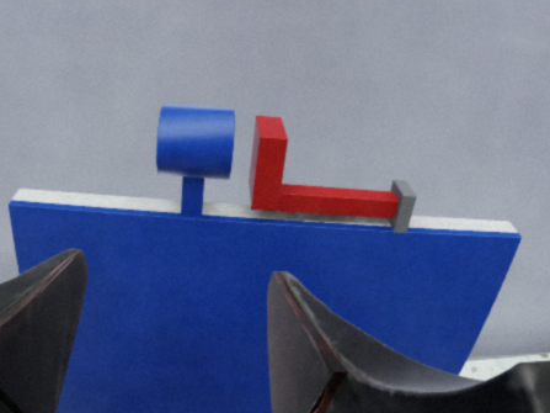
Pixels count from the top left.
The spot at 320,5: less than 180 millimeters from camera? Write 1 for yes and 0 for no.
0

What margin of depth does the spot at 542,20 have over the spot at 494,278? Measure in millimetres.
Around 157 millimeters

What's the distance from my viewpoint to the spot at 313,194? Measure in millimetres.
Around 193 millimeters

